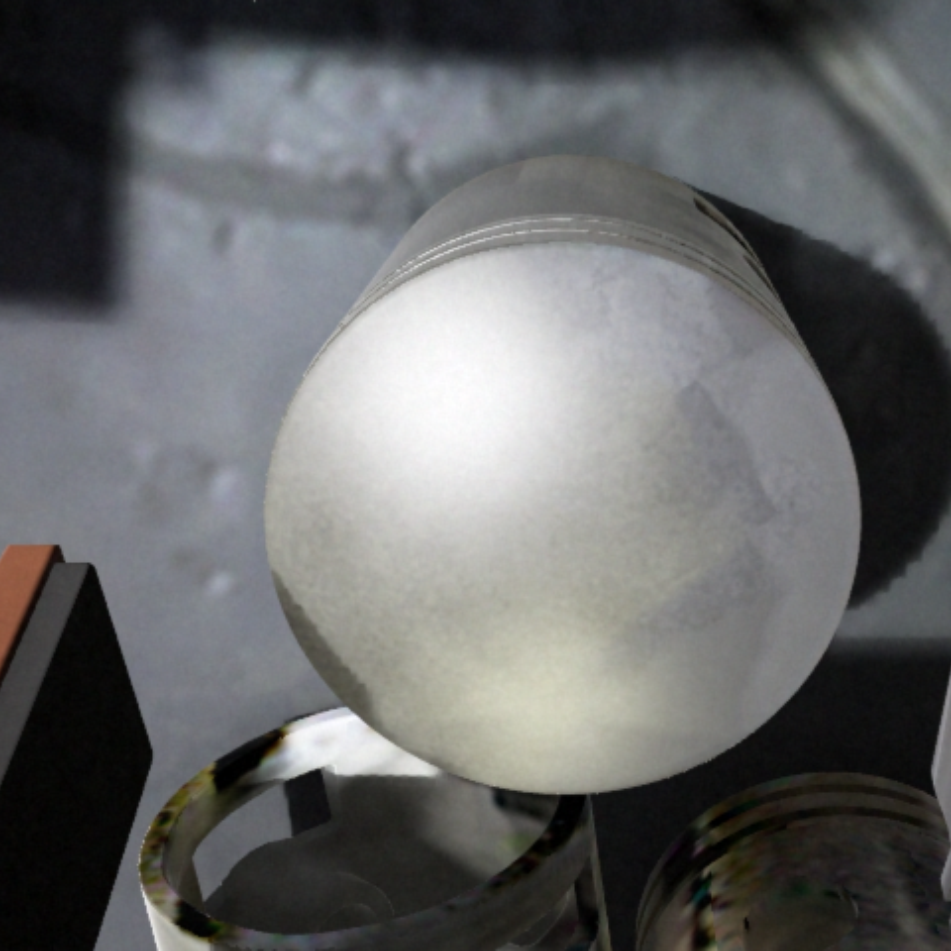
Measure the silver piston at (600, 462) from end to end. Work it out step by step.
True span: about 6.1 cm
Edges: (393, 742), (754, 255)
Apparent span = sqrt((754 - 393)^2 + (742 - 255)^2) = 606 px
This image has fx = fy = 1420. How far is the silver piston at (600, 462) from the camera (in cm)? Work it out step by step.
Depth = focal length * true span / apparent span = 1420 * 6.1 / 606 = 14.3 cm
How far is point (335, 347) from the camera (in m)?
0.128
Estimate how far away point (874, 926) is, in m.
0.172
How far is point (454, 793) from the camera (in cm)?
21.0
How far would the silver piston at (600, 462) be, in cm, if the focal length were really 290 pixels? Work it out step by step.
Depth = focal length * true span / apparent span = 290 * 6.1 / 606 = 2.9 cm
